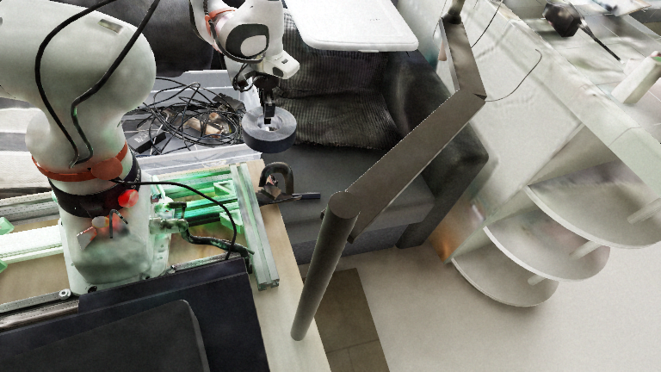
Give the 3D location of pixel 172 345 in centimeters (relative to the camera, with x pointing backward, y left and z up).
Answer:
(-40.1, 18.2, -18.4)

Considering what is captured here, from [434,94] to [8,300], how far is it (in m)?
1.263

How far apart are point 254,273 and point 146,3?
3.139 feet

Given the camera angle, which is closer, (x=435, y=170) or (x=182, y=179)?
(x=182, y=179)

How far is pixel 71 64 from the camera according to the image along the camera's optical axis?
13.36 inches

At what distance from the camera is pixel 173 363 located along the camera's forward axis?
0.391 m

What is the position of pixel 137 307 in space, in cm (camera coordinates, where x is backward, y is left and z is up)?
(-49.3, 27.3, -17.2)

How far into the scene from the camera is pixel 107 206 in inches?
20.35

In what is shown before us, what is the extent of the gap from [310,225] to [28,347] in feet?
2.380

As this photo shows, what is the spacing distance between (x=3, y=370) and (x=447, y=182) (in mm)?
1131

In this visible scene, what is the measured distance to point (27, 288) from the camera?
58.3cm

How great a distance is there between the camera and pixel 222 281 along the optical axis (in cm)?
53.5

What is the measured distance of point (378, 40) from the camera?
3.728 ft

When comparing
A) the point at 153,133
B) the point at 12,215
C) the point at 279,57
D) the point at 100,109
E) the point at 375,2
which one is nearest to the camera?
the point at 100,109

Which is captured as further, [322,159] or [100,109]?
[322,159]

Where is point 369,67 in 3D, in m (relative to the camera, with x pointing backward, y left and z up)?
(-1.276, -0.143, 0.434)

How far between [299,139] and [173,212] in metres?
0.640

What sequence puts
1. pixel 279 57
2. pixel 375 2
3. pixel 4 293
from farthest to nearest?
pixel 375 2 > pixel 279 57 > pixel 4 293

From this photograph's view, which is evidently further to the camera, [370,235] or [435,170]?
[370,235]

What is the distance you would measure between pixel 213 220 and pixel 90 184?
24.8cm

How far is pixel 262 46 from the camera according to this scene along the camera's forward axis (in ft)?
2.639

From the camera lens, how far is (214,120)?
1.278 metres

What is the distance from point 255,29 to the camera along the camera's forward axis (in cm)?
76.7
